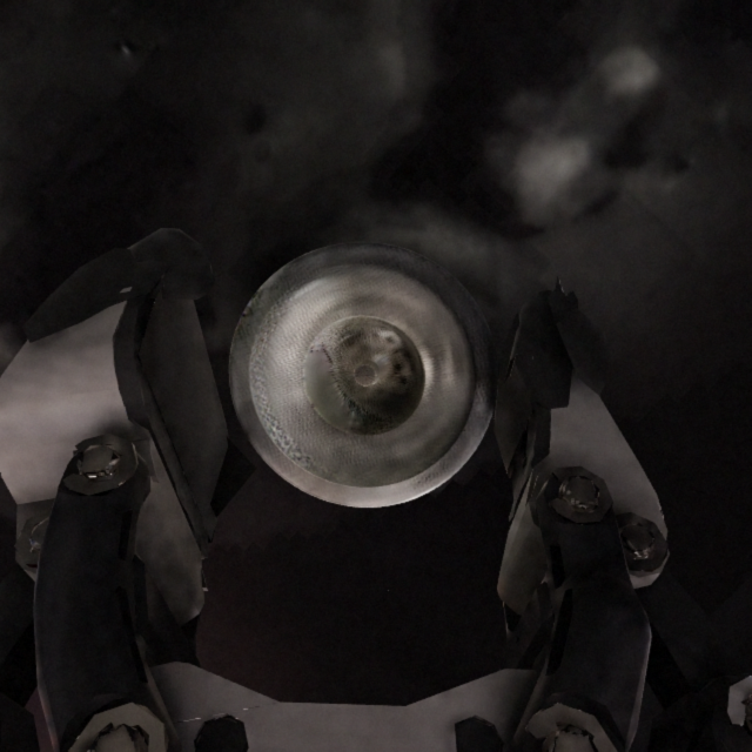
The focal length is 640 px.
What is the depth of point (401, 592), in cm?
15.8
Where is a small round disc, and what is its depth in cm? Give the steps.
Location: (351, 333)
Endpoints: (229, 374), (497, 374)
Size in the image = 497 - 229 = 268 px
Real size ~ 5.5 cm
Distance from the camera = focal length * real size / size in the image = 640 * 5.5 / 268 = 13.1 cm
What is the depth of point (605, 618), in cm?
6.7
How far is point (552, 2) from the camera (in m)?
0.137
